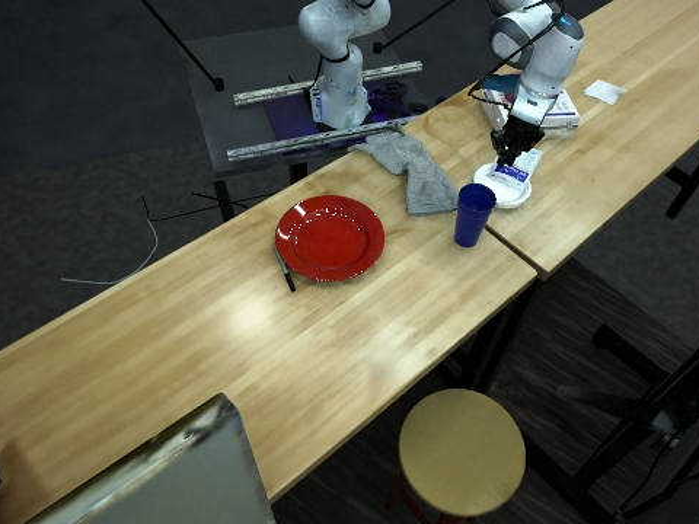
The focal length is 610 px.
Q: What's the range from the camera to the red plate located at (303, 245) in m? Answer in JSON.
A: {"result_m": 1.46}
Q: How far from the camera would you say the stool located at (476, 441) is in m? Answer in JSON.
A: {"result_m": 1.52}
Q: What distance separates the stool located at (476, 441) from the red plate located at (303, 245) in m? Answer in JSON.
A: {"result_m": 0.66}
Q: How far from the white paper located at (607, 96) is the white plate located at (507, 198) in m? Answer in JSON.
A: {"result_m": 0.60}
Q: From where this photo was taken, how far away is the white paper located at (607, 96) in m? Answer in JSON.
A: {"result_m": 1.84}
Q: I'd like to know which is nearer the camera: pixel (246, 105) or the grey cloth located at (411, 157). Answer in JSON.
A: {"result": "grey cloth located at (411, 157)"}
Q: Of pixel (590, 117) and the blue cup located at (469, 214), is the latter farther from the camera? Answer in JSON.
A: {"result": false}
